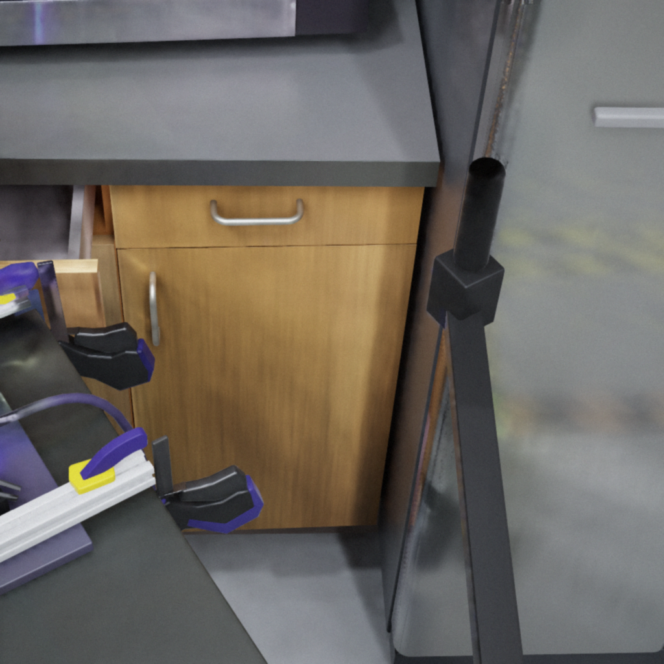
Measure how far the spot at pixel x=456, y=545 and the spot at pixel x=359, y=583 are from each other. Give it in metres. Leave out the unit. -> 0.44
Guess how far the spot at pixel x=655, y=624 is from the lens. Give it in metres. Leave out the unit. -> 1.77
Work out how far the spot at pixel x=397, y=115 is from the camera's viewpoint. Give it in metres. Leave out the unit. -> 1.39
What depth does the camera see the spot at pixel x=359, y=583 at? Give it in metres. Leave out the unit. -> 1.99
